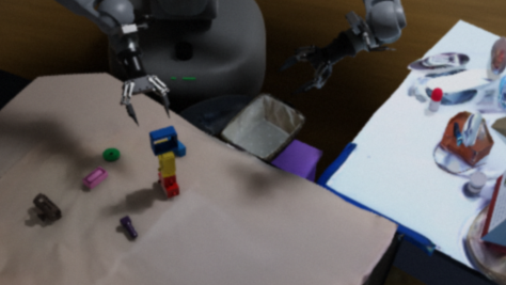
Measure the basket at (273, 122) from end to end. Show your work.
Actual span: about 18.8 cm
Endpoints: (243, 108), (284, 150)
Span in the image = sqrt((284 - 243)^2 + (150 - 108)^2) = 59 px
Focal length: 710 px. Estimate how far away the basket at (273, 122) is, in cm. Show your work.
Distance from the camera = focal length * actual span / span in the image = 710 * 18.8 / 59 = 226.2 cm
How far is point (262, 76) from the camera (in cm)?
250.3
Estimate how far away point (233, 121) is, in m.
2.217
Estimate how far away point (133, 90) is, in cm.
183.1
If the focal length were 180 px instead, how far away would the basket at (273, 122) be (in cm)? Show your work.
Distance from the camera = focal length * actual span / span in the image = 180 * 18.8 / 59 = 57.4 cm
